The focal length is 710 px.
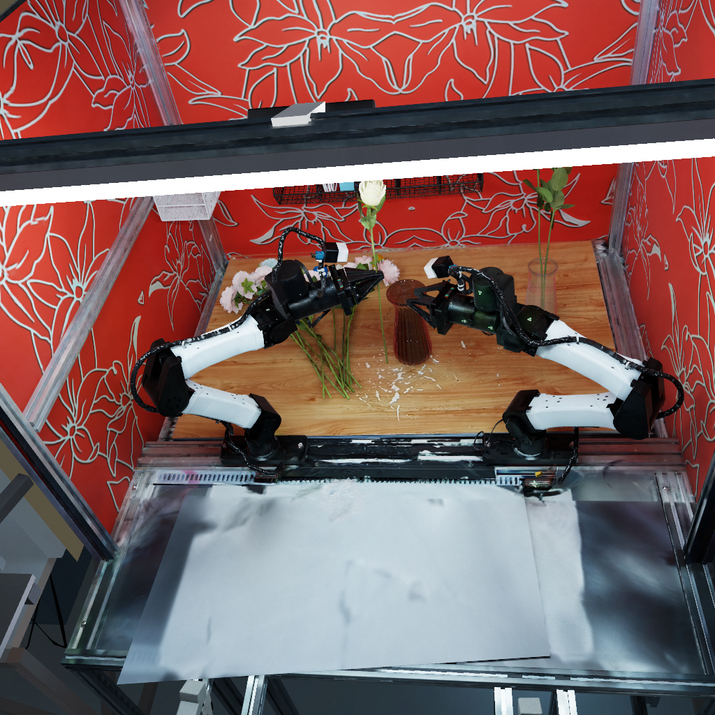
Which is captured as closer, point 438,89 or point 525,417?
point 525,417

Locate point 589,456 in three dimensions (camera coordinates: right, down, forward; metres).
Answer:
(0.508, 0.216, 1.560)

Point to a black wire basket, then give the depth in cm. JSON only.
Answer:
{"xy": [481, 177], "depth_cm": 182.7}

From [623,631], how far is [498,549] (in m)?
0.27

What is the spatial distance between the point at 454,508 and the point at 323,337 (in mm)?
647

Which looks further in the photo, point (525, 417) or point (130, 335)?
point (130, 335)

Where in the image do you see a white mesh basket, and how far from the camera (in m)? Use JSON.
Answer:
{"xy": [208, 197], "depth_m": 1.790}

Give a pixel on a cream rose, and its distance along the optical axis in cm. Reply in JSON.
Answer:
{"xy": [370, 197], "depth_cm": 131.3}

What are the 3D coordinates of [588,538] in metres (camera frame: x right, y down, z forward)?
(0.461, 0.362, 1.425)

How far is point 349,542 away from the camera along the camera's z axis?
1.49m

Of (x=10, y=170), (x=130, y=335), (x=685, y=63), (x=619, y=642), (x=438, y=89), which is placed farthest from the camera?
(x=438, y=89)

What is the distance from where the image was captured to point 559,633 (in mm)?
1301

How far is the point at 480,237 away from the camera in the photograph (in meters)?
2.13

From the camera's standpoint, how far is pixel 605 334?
1808 mm

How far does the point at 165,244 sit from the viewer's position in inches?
75.17

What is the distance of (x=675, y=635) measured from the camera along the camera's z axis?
1270 mm

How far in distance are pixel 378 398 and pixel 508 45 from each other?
2.992ft

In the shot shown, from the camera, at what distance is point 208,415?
4.833 feet

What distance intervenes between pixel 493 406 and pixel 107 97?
1139mm

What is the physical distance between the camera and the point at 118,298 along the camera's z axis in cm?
164.4
